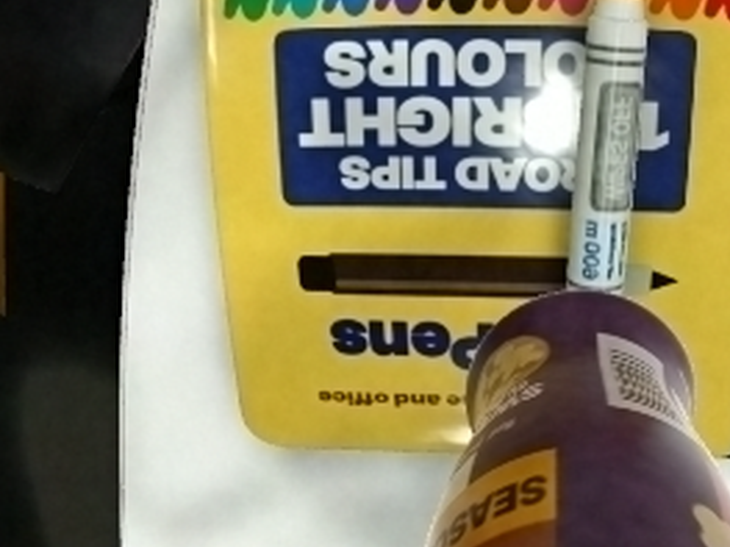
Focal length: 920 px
What depth would a depth sensor at the camera report for the pen at 614,204? No need to be exact.
Answer:
~0.23 meters
The surface at 423,93 and the surface at 162,290: which is further from the camera?
Answer:
the surface at 162,290
Is the surface at 723,217 further away from the camera than the surface at 389,415? Reply YES or NO.
Answer:
NO
which is nearer, the surface at 170,506 or the surface at 345,79
Answer:
the surface at 345,79
How far does the camera sit from the surface at 659,154? No need to be exact.
Answer:
~0.24 meters
Tell me the distance between the surface at 659,154 and the pen at 614,204. No need to be exact.
Answer:
~0.02 meters
